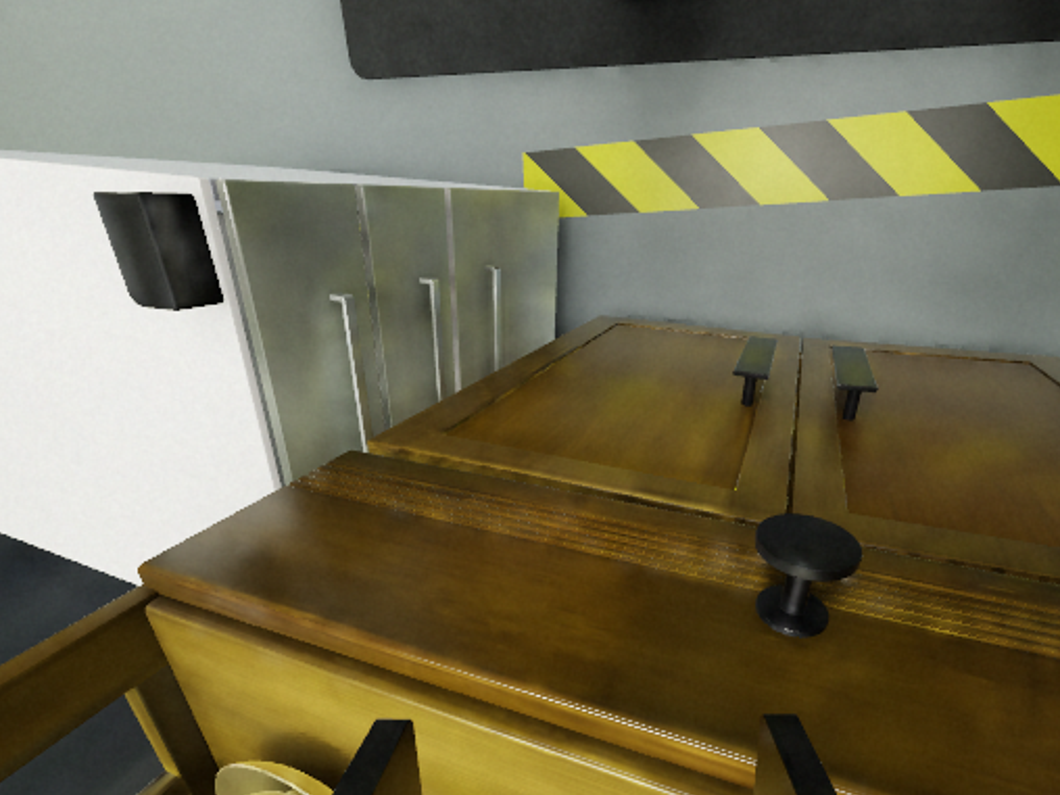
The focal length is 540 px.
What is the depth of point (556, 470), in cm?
38.2
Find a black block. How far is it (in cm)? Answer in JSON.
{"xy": [176, 243], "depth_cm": 35.1}
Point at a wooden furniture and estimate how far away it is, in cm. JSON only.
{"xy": [693, 635], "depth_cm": 23.9}
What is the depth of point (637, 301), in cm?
90.6
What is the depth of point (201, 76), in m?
1.002
